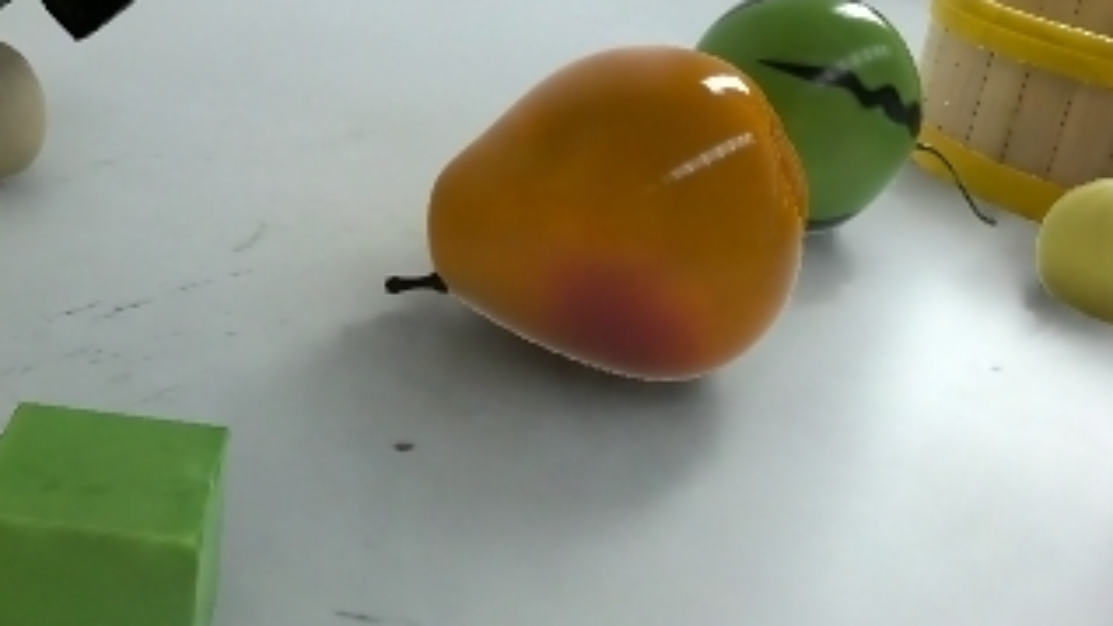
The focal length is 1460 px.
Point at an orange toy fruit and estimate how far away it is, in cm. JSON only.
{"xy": [628, 176], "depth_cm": 31.3}
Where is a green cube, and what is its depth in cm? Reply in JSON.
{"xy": [71, 592], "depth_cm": 20.8}
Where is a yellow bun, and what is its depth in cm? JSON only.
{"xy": [1093, 267], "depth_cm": 42.4}
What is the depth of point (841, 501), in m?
0.310
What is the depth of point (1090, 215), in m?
0.430
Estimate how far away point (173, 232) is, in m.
0.401
